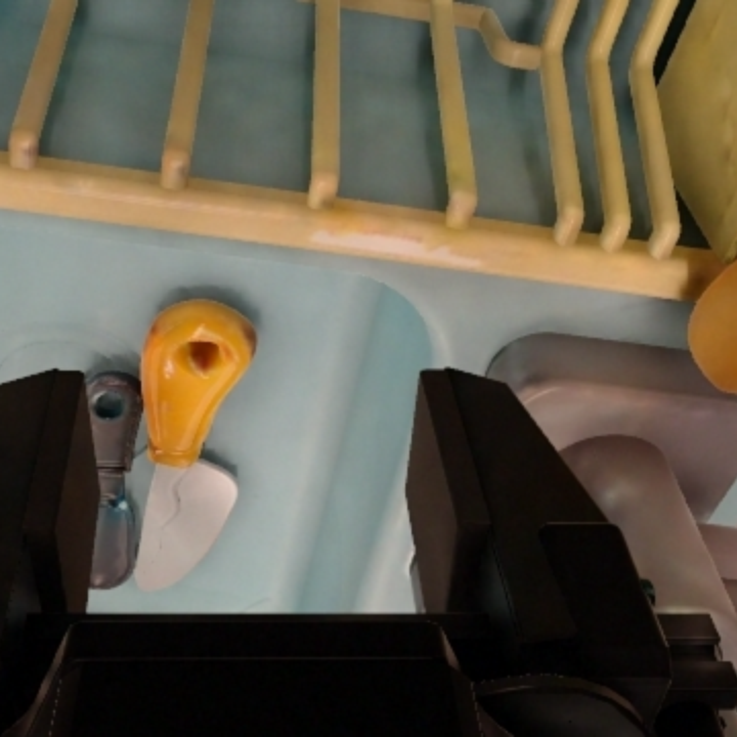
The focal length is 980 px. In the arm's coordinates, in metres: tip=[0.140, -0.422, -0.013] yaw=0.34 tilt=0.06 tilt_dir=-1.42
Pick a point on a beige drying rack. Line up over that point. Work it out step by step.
Beige drying rack: pixel (733, 127)
Going straight down, the gripper lands at: (258, 252)
Error right in the picture ~ 0.084 m
Error up in the picture ~ 0.021 m
Picture right, in the arm's axes = (cos(yaw), sin(yaw)) = (cos(0.34), sin(0.34)) = (0.943, 0.333)
Picture up, in the arm's axes = (-sin(yaw), cos(yaw)) = (-0.333, 0.943)
Move = error right * picture right + error up * picture up = 0.084 * (0.943, 0.333) + 0.021 * (-0.333, 0.943) = (0.072, 0.048) m
New position = tip + move = (0.140, -0.422) + (0.072, 0.048) = (0.212, -0.374) m
Distance to move = sqrt(0.072**2 + 0.048**2) = 0.087 m
Lined up before the move (within 0.02 m)? 0.087 >= 0.02, so no
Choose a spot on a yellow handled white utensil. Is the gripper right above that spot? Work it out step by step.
Yellow handled white utensil: pixel (183, 500)
Going straight down, the gripper lands at: (258, 252)
Error right in the picture ~ -0.023 m
Error up in the picture ~ -0.129 m
Picture right, in the arm's axes = (cos(yaw), sin(yaw)) = (cos(0.34), sin(0.34)) = (0.943, 0.333)
Picture up, in the arm's axes = (-sin(yaw), cos(yaw)) = (-0.333, 0.943)
Move = error right * picture right + error up * picture up = -0.023 * (0.943, 0.333) + (-0.129) * (-0.333, 0.943) = (0.021, -0.129) m
New position = tip + move = (0.140, -0.422) + (0.021, -0.129) = (0.161, -0.551) m
Distance to move = sqrt(0.021**2 + (-0.129)**2) = 0.131 m
Lined up (within 0.02 m)? 0.131 >= 0.02, so no
